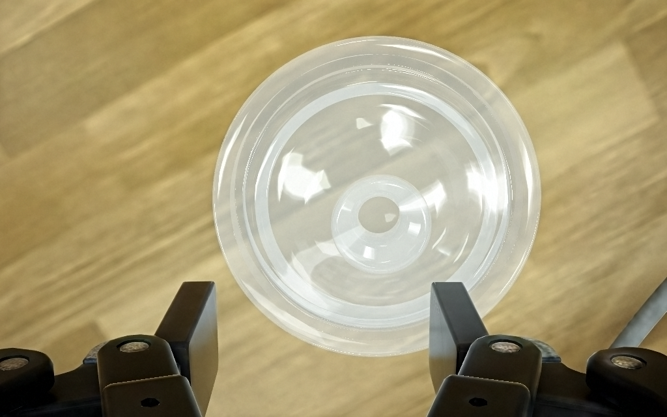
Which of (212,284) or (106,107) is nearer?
(212,284)

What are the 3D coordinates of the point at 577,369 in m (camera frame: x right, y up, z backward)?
(0.077, -0.050, -0.246)

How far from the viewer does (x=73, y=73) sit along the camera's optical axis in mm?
226

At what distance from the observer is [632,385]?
0.116m

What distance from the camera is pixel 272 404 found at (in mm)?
249

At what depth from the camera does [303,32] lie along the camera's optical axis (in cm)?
22.3

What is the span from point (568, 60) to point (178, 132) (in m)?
0.115

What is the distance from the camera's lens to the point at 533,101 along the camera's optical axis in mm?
227

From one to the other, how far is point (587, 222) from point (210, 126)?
116 mm

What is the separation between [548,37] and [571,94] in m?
0.018

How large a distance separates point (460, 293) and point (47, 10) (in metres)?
0.143

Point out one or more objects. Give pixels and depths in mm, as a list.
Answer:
- clear round plastic lid (331, 193): 213 mm

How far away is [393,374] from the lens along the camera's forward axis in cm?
24.7

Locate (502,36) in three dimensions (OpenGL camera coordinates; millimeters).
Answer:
(48, 49, -223)

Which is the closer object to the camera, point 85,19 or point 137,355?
point 137,355

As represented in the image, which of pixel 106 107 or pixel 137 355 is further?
pixel 106 107

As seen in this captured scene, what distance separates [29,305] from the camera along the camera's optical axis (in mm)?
242

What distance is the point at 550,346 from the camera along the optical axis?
14.3cm
